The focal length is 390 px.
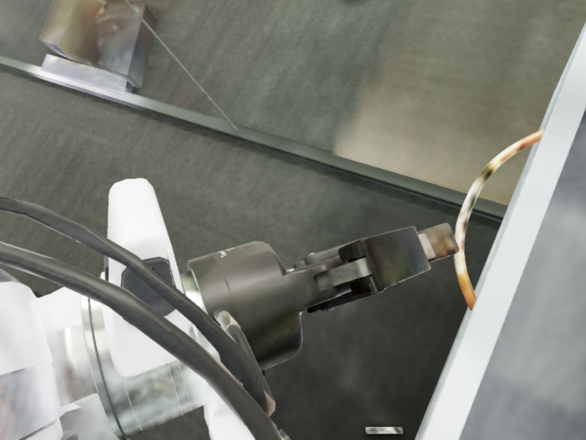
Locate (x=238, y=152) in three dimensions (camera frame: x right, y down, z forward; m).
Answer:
(-0.130, -0.161, 0.945)

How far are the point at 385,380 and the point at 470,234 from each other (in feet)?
0.995

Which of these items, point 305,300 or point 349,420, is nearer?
point 305,300

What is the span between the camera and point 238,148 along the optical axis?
37.39 inches

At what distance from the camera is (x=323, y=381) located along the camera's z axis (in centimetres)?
71.5

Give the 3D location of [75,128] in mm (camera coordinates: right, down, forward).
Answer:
(-644, -270, 1166)

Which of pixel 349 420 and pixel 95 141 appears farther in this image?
pixel 95 141

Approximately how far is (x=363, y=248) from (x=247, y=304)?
66 millimetres

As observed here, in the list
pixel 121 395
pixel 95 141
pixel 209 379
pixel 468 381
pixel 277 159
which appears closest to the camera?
pixel 209 379

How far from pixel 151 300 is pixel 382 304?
0.610m

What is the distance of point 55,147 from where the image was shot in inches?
45.94

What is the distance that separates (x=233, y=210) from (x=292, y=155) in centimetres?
18.4

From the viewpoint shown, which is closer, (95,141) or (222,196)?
(222,196)

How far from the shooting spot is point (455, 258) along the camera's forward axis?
0.279 m

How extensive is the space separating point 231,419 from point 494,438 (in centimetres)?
24.6

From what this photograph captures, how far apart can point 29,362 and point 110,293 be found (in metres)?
0.056

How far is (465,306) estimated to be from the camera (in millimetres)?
681

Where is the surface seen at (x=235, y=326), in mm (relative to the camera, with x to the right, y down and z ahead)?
(-23, 43, 158)

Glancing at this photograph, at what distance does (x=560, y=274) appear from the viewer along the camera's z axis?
0.346 m

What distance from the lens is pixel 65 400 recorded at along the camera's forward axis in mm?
166

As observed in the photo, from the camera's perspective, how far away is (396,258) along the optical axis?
0.693ft

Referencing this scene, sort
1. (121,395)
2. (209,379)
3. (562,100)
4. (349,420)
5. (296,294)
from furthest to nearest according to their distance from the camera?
(349,420)
(562,100)
(296,294)
(121,395)
(209,379)

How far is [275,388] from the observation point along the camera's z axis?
73.8 centimetres
